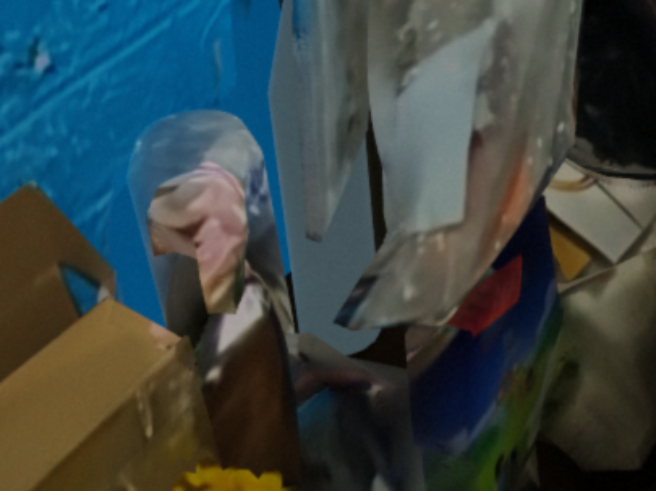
Measured in 3D, the distance from pixel (83, 431) to pixel (501, 404) is 11 in.
When pixel (501, 404) and pixel (83, 431) are compared by camera distance, the farther is pixel (501, 404).
The depth of pixel (130, 464) is 22 in.
When pixel (583, 132) and pixel (528, 49) are compared by distance to the camera, the closer is pixel (528, 49).
